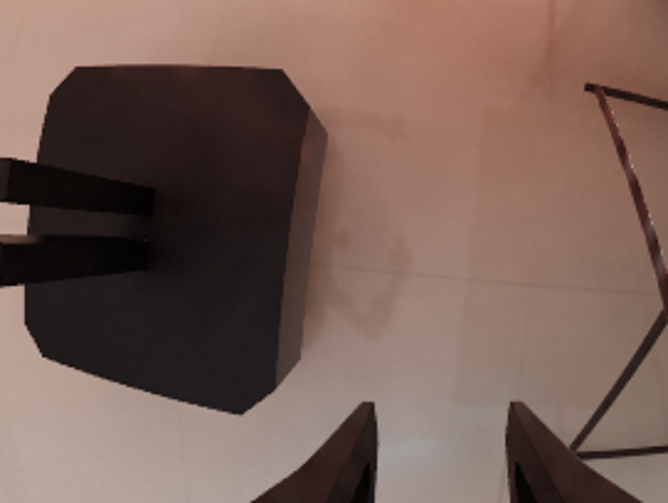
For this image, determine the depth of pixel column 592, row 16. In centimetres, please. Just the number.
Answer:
86.6
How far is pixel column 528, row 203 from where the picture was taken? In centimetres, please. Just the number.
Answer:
90.9
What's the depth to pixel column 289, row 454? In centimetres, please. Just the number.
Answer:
100.8
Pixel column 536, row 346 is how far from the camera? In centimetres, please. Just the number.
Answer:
91.4
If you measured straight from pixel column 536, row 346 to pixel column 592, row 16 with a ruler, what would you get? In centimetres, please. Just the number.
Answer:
83.6
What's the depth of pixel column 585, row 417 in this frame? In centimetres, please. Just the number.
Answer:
89.9
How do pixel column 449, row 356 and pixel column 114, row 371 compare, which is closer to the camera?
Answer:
pixel column 114, row 371
